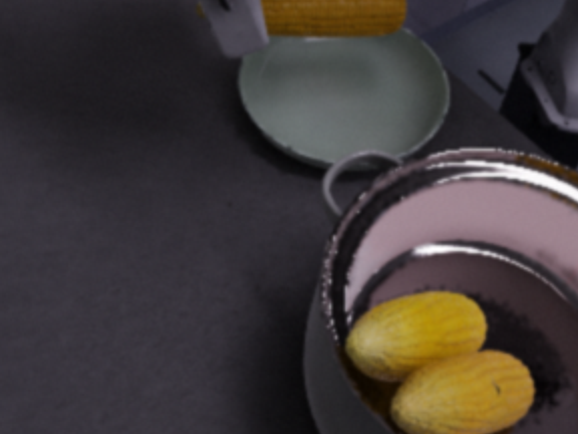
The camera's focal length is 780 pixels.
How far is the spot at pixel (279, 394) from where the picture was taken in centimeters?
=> approx. 58.4 cm
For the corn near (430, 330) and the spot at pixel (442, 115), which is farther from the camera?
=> the spot at pixel (442, 115)
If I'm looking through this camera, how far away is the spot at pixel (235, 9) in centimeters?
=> approx. 56.2 cm
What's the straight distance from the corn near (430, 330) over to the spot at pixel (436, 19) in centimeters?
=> approx. 154.8 cm
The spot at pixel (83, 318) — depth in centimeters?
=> approx. 61.5 cm
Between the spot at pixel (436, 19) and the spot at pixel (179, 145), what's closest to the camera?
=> the spot at pixel (179, 145)
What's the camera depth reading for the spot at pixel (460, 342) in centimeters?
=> approx. 47.1 cm
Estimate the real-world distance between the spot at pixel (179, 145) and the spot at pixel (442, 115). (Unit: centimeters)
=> approx. 24.1 cm
